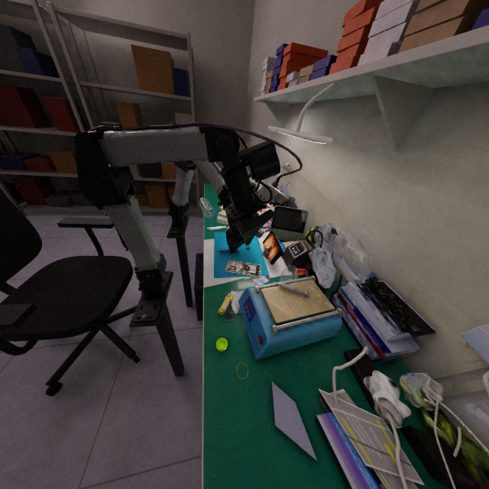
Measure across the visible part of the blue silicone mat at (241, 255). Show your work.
Actual size ≈ 22.7 cm
Endpoints: (213, 255), (262, 255)
Apparent size = 262 - 213 = 49 px
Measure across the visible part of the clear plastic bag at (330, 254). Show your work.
Actual size ≈ 16.9 cm
Endpoints: (311, 257), (365, 251)
Apparent size = sqrt((365 - 311)^2 + (257 - 251)^2) = 54 px
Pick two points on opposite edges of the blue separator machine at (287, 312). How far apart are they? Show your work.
Actual size ≈ 25.9 cm
Endpoints: (245, 325), (328, 300)
Apparent size = sqrt((328 - 245)^2 + (325 - 300)^2) = 87 px
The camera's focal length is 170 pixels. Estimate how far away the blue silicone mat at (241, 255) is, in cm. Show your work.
Distance from the camera = focal length * actual size / apparent size = 170 * 22.7 / 49 = 78.8 cm
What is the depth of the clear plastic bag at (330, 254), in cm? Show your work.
Distance from the camera = focal length * actual size / apparent size = 170 * 16.9 / 54 = 53.2 cm
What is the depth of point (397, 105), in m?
0.420
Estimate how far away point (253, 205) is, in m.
0.438
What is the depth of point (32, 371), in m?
0.953
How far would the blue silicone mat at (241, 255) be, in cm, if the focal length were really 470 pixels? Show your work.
Distance from the camera = focal length * actual size / apparent size = 470 * 22.7 / 49 = 217.7 cm
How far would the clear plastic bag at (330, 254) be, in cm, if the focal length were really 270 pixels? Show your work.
Distance from the camera = focal length * actual size / apparent size = 270 * 16.9 / 54 = 84.5 cm
